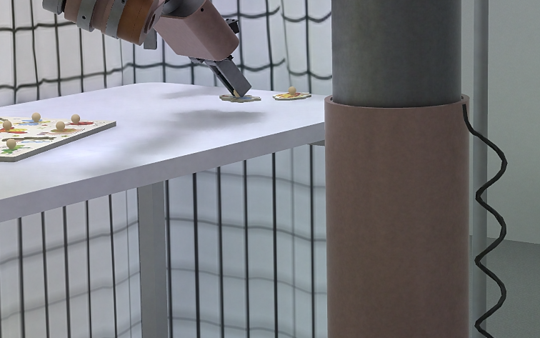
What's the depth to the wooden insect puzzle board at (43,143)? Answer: 2.10 metres
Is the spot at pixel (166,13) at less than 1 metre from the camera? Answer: No
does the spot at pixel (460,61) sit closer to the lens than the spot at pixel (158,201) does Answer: Yes
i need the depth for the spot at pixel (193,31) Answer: 2.24 metres
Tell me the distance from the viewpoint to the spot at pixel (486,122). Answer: 2.47 metres
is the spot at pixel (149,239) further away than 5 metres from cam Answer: No
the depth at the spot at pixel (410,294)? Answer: 1.97 metres
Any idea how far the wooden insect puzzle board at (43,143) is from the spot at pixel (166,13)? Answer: 0.29 metres
